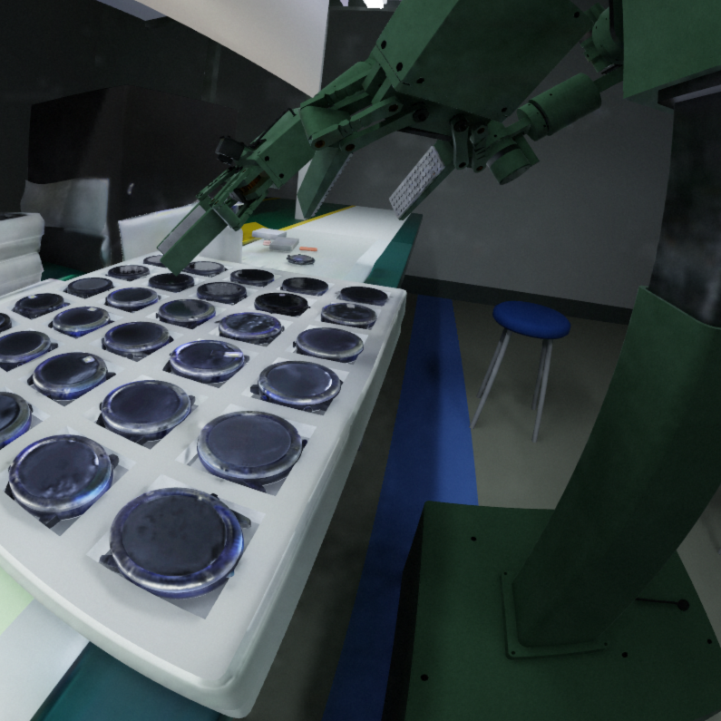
**Question:** From where this photo was taken, how far away is the spot at pixel (339, 171)? Measure in cm.
**Answer:** About 23.7 centimetres

**Question:** How far are the spot at pixel (258, 150) and the spot at pixel (139, 194) from each other? Measure in cm.
**Answer:** About 27.0 centimetres

**Question:** Tell me which of the spot at pixel (334, 280) and the spot at pixel (336, 345) sits nearer to the lens.
**Answer:** The spot at pixel (336, 345)

**Question:** What's the straight distance from the spot at pixel (35, 397) over to the spot at pixel (334, 280)? Measure in cm.
**Answer:** About 34.3 centimetres

**Question:** By how much does the camera's distance to the spot at pixel (258, 150) exceed its distance to the spot at pixel (35, 397)? Measure in cm.
**Answer:** About 17.6 centimetres

**Question:** Find the depth of the spot at pixel (247, 261). Measure in cm.
**Answer:** About 70.7 centimetres

**Question:** Between the spot at pixel (247, 261) and the spot at pixel (339, 171), how far is it? Measure in cm.
**Answer:** About 51.2 centimetres

**Question:** does the camera sit more than 100 centimetres from the spot at pixel (139, 194)
True or false?
**Answer:** False

